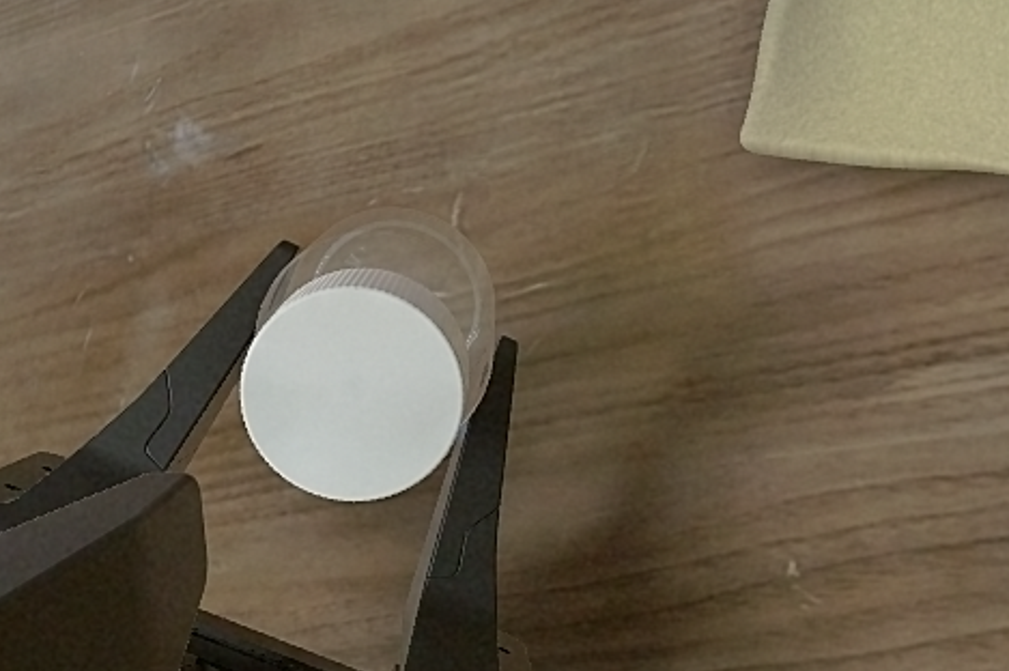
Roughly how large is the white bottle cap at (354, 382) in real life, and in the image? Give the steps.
Real span ≈ 3.9 cm
Edges: (354, 268), (354, 500)
Apparent span = 500 - 268 = 232 px
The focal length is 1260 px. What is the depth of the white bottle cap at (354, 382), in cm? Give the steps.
Depth = focal length * real span / apparent span = 1260 * 3.9 / 232 = 21.2 cm
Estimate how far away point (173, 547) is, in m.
0.10
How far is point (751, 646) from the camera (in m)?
0.31
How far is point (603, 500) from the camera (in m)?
0.34
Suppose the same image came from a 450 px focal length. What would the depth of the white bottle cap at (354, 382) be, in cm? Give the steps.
Depth = focal length * real span / apparent span = 450 * 3.9 / 232 = 7.6 cm
